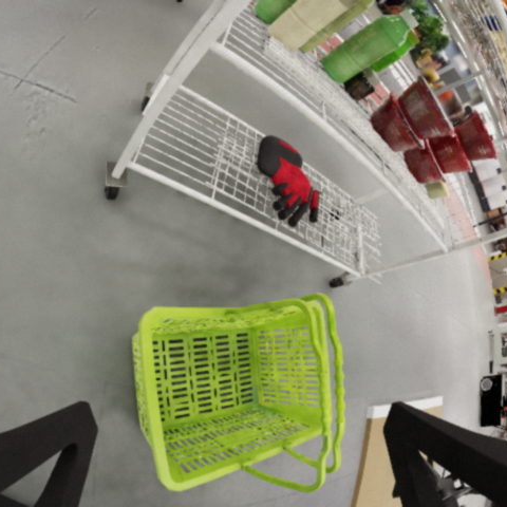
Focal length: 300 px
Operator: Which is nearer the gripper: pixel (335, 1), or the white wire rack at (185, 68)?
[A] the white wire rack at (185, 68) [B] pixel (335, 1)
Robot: A
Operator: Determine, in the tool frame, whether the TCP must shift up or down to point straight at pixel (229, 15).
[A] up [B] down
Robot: A
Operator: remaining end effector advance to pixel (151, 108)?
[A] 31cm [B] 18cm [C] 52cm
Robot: A
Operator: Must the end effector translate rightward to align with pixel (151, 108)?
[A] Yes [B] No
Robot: B
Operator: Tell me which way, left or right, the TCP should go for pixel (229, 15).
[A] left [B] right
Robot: A
